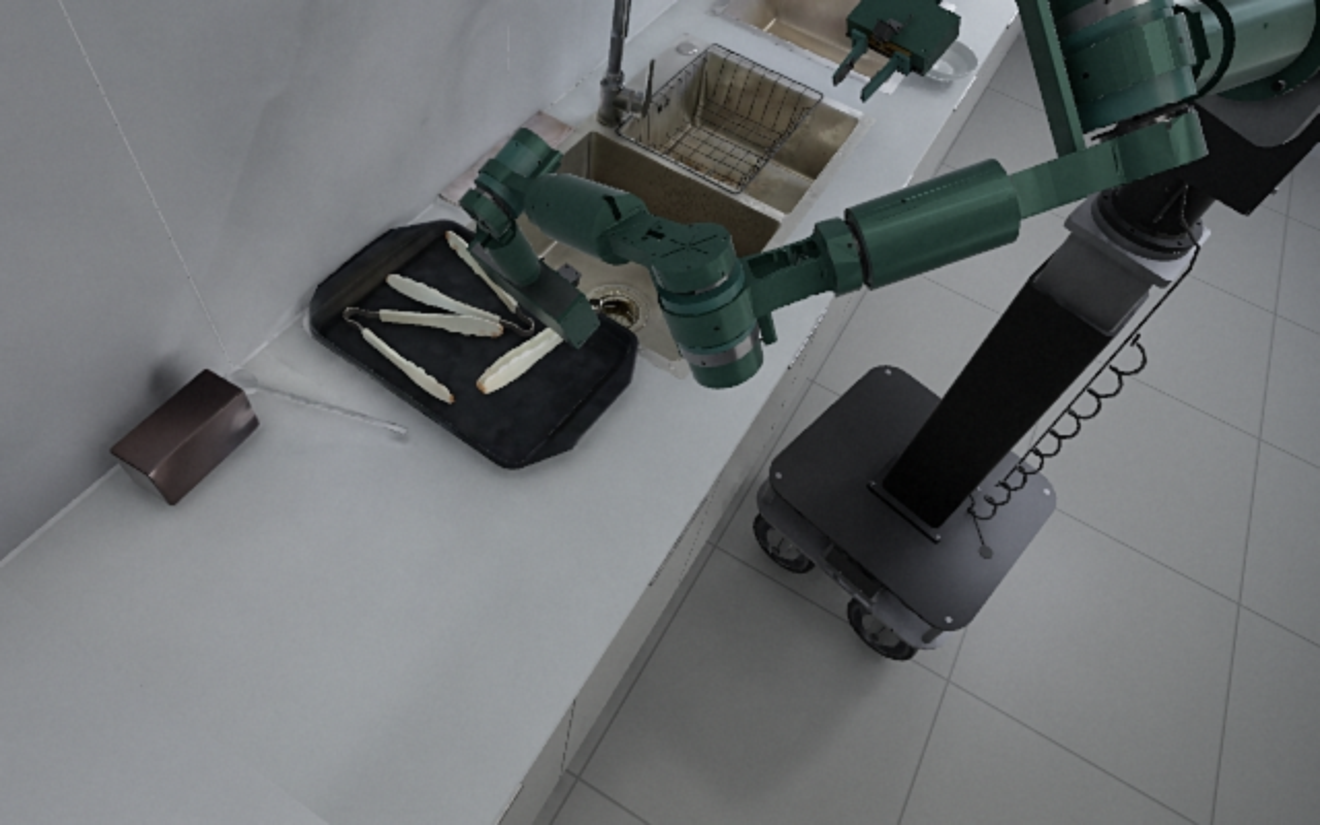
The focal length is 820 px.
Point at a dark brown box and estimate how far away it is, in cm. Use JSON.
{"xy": [203, 438], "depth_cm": 92.3}
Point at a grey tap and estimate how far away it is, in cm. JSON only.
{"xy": [619, 100], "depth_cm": 140.0}
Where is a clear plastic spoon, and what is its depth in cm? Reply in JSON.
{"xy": [252, 384], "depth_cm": 103.7}
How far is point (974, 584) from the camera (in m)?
1.556
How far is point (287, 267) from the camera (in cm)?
104.9
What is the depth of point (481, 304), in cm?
116.6
